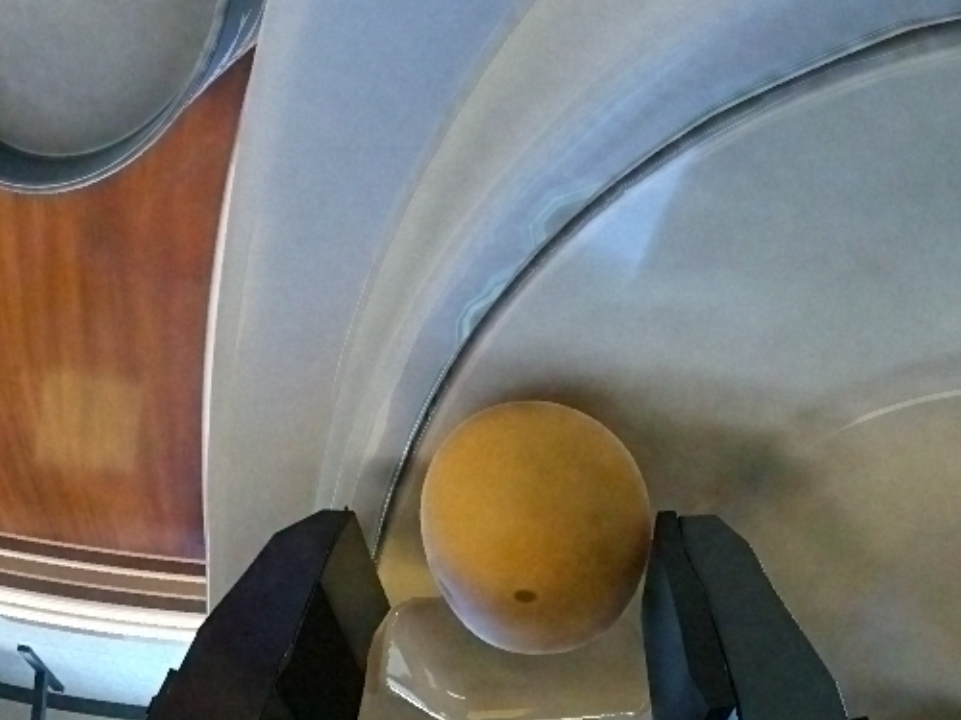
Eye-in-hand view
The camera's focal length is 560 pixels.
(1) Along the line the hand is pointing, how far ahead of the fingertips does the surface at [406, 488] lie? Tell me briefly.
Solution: Looks like 1.9 cm.
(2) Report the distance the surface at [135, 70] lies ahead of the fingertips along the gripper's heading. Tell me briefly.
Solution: Approx. 1.7 cm.
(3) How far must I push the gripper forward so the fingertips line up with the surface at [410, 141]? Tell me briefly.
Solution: About 0.7 cm, forward only.
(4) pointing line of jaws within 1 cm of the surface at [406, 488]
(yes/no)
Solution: No.
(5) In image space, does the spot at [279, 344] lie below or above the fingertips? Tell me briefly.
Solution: The spot at [279, 344] appears above the fingertips in the picture.
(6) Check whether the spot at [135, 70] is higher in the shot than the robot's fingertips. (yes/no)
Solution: Yes.
